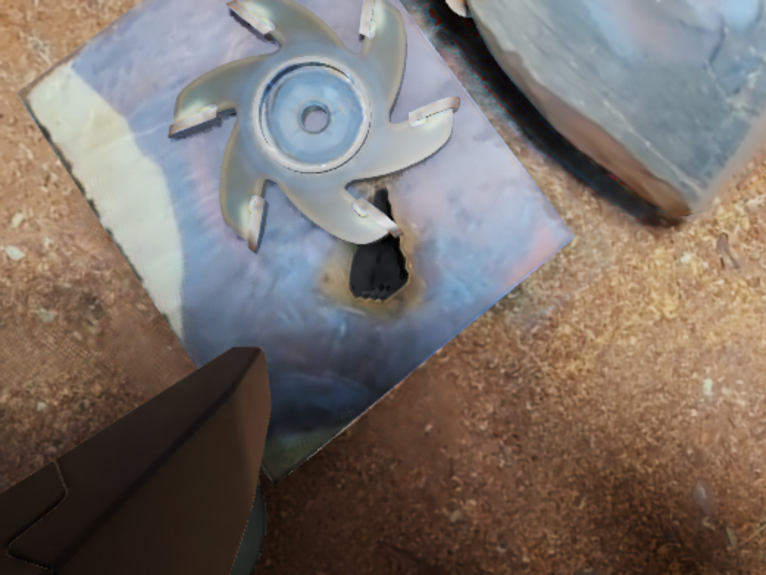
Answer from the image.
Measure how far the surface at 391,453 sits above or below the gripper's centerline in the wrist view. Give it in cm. down 23.0 centimetres
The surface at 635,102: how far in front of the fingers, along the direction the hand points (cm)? 22.4 centimetres
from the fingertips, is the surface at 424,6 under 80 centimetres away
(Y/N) Y
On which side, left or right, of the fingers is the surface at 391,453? left
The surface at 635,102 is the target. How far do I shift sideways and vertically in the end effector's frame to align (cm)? right 4.8 centimetres and down 2.1 centimetres
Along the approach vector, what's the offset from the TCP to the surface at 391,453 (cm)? 27.9 centimetres
